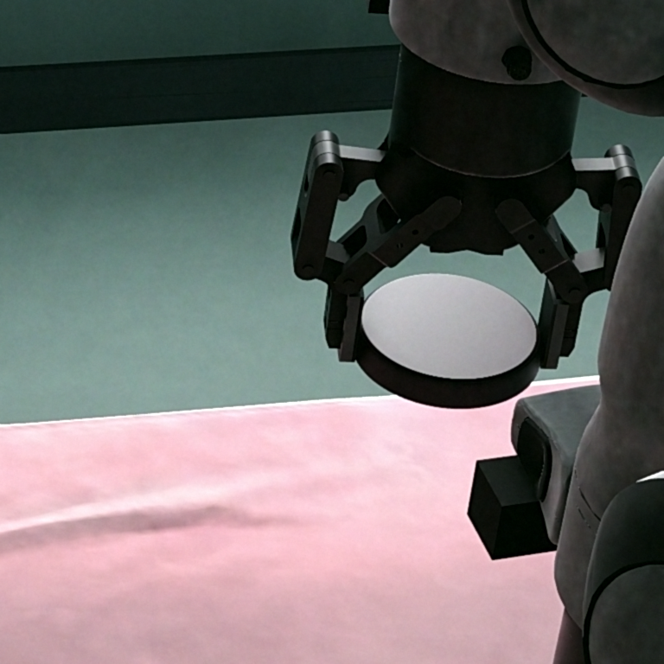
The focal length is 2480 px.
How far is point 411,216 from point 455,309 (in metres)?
0.079

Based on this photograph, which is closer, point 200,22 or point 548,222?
point 548,222

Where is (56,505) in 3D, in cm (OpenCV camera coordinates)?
(-13.2, 8.3, 118.5)

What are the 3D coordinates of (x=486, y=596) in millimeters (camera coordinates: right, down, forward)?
(72, 124, 1164)

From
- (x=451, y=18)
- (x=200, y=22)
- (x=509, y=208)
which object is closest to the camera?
(x=451, y=18)

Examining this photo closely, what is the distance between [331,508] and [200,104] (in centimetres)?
164.4

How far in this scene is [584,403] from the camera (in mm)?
856

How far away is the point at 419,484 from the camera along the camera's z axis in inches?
48.23

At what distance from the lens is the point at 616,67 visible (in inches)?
32.11

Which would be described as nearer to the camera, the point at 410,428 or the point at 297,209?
the point at 297,209

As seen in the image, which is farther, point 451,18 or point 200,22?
point 200,22

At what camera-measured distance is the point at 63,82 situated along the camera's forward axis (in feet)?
8.980

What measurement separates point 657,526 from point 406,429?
617 mm

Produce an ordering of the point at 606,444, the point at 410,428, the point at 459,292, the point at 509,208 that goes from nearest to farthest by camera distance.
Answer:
the point at 606,444 → the point at 509,208 → the point at 459,292 → the point at 410,428

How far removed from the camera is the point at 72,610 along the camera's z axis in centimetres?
112.7

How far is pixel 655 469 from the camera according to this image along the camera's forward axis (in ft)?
2.474

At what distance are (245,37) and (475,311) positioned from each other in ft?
5.682

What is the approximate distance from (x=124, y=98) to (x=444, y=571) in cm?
166.5

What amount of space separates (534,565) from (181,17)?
64.76 inches

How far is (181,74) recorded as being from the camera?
277.4cm

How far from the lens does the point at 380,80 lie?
2.856 metres

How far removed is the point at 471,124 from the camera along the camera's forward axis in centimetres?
97.3

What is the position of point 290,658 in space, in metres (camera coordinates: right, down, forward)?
(-0.019, 0.147, 1.119)
